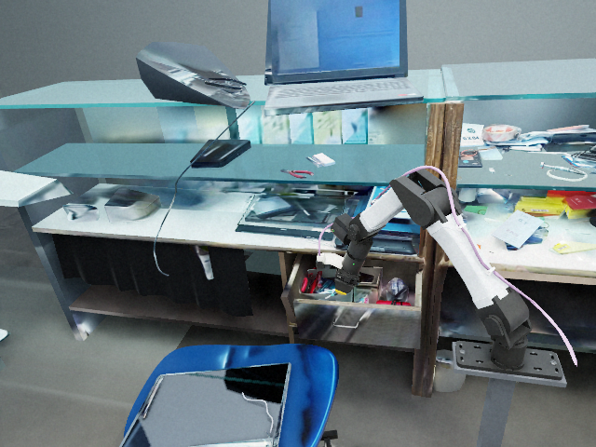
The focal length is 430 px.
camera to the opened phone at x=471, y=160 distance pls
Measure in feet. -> Approximately 4.1 feet
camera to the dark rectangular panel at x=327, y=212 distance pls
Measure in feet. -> Approximately 5.0 feet
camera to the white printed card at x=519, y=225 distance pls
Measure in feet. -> Approximately 4.3 feet
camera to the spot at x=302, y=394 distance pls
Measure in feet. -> Approximately 3.3 feet
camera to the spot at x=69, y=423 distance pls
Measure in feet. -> Approximately 5.2 feet
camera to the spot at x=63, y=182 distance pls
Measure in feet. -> Approximately 5.9 feet
